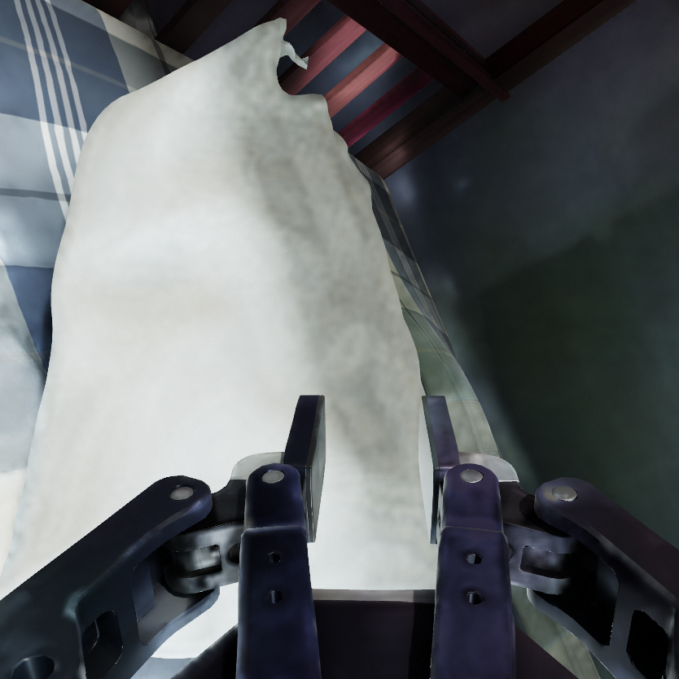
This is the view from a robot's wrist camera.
The z-distance from the camera to the spot at (370,449) is 19 inches.
The straight-line distance between the spot at (403,10) and the spot at (370,449) is 26 inches.
Of the spot at (213,75) and the spot at (403,10), the one farther from the camera is the spot at (403,10).
From the spot at (394,107) to the spot at (569,117) it is 12 inches.
